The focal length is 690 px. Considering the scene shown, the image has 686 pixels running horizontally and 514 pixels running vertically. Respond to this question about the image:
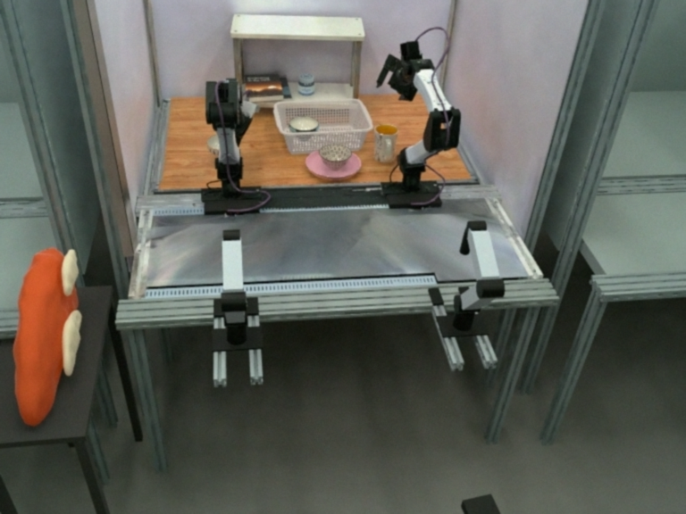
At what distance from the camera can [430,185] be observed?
238.3cm

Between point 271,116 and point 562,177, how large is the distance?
46.69 inches

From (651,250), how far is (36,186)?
2033 mm

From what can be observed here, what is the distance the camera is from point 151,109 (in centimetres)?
274.5

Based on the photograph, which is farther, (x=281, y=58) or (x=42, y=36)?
(x=281, y=58)

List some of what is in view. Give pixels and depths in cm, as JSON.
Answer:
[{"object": "white shelf rack", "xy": [294, 28], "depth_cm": 262.2}, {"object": "white plastic bin", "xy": [281, 115], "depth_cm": 267.1}]

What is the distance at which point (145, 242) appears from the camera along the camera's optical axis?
211.6 cm

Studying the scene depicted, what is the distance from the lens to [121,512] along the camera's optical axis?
222.6 cm

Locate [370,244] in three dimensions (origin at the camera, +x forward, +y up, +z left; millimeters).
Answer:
(2140, 37, -85)

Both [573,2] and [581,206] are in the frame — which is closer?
[573,2]

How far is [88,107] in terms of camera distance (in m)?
1.76

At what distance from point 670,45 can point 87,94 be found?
2522 mm

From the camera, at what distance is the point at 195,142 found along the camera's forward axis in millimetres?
2598

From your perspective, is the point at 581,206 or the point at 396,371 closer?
the point at 581,206

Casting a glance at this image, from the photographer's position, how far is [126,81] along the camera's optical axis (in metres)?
2.15

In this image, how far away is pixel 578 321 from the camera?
9.957 feet

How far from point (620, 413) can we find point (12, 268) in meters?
2.20

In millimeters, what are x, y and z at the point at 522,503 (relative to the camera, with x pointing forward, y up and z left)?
(2318, -832, -603)
